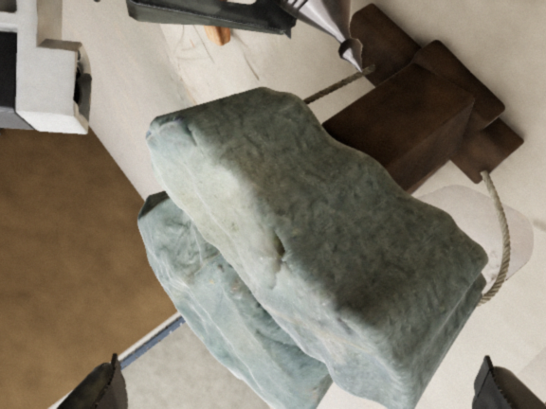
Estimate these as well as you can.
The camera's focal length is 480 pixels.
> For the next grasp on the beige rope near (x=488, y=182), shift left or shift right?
Right.
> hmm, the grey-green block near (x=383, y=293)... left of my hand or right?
Right.
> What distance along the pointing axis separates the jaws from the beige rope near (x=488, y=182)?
31.4 cm.
